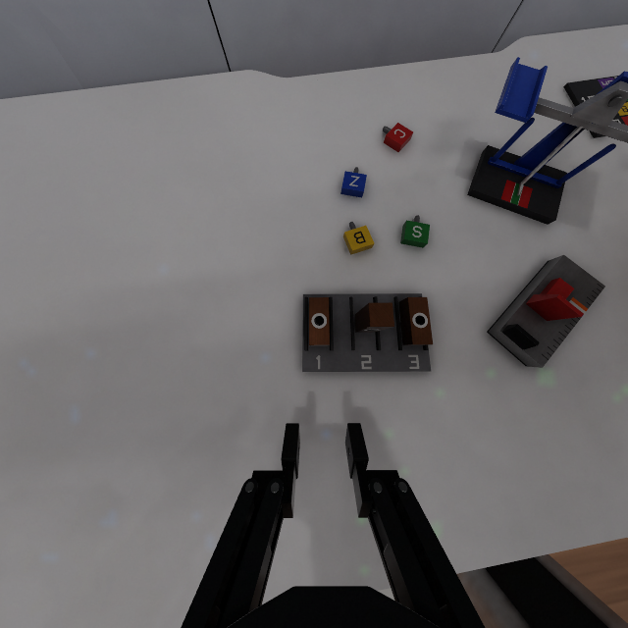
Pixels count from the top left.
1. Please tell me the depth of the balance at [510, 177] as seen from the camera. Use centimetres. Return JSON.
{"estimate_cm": 21.6}
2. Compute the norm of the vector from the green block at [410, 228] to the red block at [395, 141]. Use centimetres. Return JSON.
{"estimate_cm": 11.8}
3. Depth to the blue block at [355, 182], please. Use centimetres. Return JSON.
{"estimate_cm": 21.3}
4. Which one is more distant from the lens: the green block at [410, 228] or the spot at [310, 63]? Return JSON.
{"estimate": "spot at [310, 63]"}
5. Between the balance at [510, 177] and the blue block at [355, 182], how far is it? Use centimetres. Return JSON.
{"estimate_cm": 18.3}
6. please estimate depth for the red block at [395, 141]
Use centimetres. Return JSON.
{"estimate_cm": 22.4}
